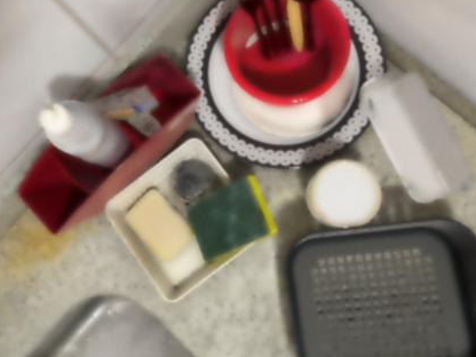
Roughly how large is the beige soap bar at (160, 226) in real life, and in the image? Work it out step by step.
Physical size ≈ 8.3 cm
Edges: (137, 202), (181, 247)
Apparent size = sqrt((181 - 137)^2 + (247 - 202)^2) = 63 px
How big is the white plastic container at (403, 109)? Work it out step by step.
Physical size ≈ 16.6 cm
Edges: (382, 73), (448, 197)
Apparent size = sqrt((448 - 382)^2 + (197 - 73)^2) = 140 px
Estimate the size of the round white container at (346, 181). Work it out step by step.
Physical size ≈ 8.2 cm
Edges: (306, 193), (381, 193)
Apparent size = 381 - 306 = 75 px
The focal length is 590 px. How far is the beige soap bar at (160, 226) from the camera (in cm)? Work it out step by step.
Distance from the camera = focal length * physical size / apparent size = 590 * 8.3 / 63 = 77.7 cm
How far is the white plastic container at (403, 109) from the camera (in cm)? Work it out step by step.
Distance from the camera = focal length * physical size / apparent size = 590 * 16.6 / 140 = 70.0 cm
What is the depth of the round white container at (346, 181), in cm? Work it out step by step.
Distance from the camera = focal length * physical size / apparent size = 590 * 8.2 / 75 = 64.5 cm
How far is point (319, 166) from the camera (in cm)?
77.8
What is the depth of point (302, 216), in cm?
77.0
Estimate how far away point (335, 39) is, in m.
0.725
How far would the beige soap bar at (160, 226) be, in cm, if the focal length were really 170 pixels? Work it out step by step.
Distance from the camera = focal length * physical size / apparent size = 170 * 8.3 / 63 = 22.4 cm
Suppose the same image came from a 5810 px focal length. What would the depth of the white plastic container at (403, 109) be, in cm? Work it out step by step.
Distance from the camera = focal length * physical size / apparent size = 5810 * 16.6 / 140 = 688.9 cm
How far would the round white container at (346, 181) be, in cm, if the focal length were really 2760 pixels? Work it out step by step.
Distance from the camera = focal length * physical size / apparent size = 2760 * 8.2 / 75 = 301.8 cm
